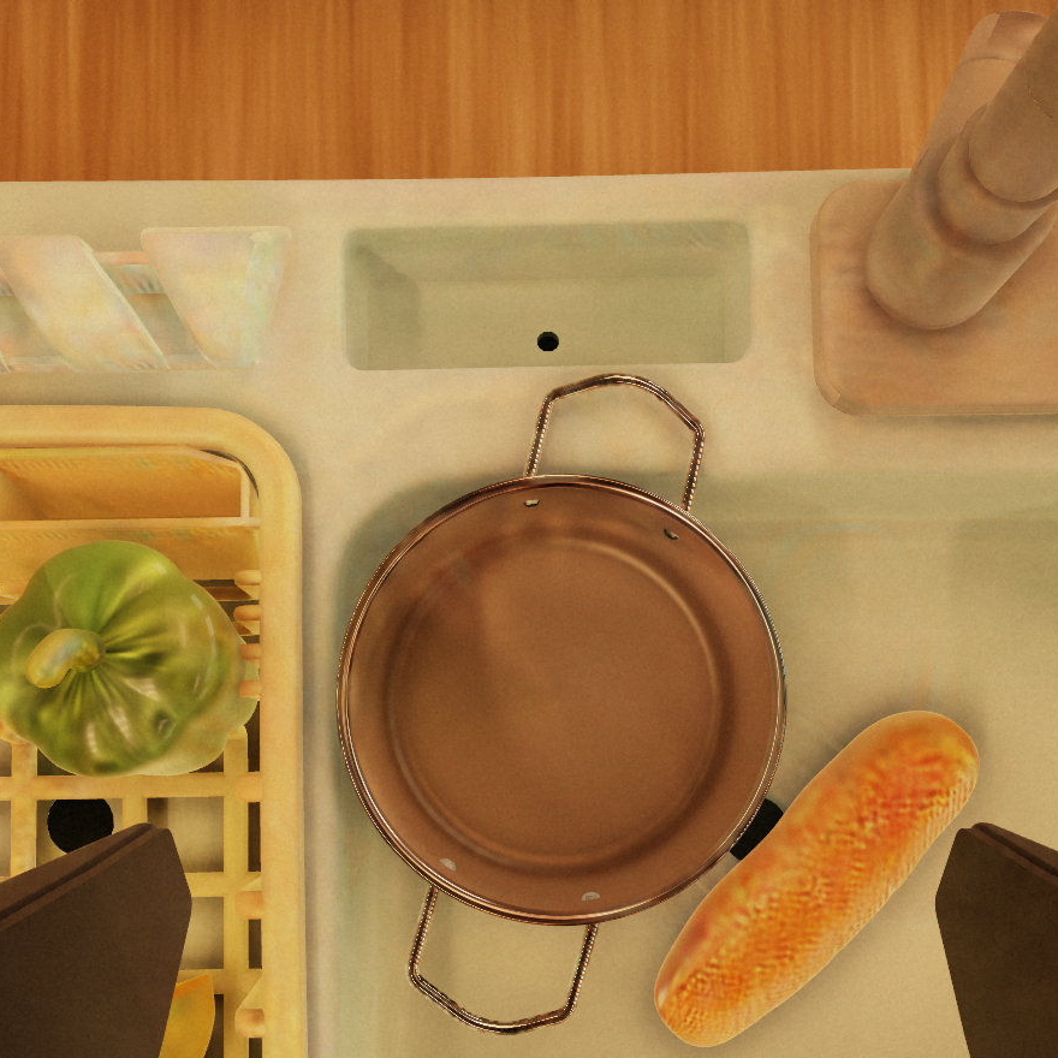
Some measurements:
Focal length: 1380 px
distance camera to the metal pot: 35.8 cm
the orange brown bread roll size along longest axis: 10.2 cm
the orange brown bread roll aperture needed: 3.1 cm
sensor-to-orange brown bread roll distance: 32.9 cm
